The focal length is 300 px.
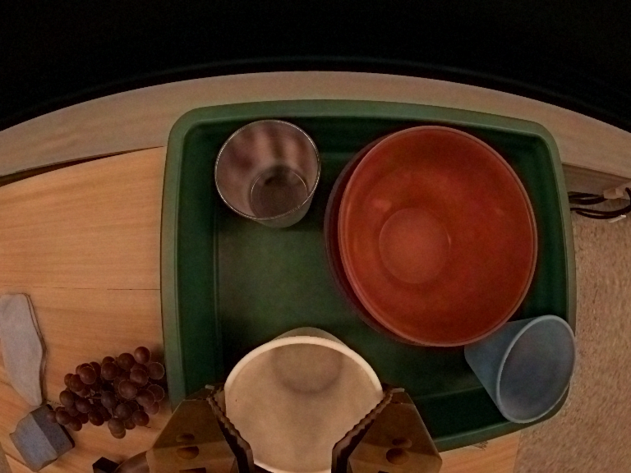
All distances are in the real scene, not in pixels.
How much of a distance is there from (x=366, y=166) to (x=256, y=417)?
17.7 centimetres

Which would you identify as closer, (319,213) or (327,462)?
(327,462)

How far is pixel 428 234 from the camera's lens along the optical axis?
0.25 m

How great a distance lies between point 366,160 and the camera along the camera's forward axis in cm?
18.3

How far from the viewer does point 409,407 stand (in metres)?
0.12

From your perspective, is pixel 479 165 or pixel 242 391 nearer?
pixel 242 391

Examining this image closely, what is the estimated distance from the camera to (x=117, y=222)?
270mm

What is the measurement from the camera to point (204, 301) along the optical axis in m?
0.24

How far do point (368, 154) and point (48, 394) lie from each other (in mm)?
459

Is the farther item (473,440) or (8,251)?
(8,251)

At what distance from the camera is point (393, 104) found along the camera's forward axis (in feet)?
0.68

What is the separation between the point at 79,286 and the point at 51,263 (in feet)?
0.19

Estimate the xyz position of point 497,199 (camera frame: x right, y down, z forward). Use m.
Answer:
(0.140, -0.028, 0.203)

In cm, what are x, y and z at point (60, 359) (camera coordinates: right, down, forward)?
(-30.6, 14.7, 25.0)

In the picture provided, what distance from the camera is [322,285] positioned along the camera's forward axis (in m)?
0.26

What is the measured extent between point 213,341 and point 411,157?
0.23 m

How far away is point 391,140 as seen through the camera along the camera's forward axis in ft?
0.61
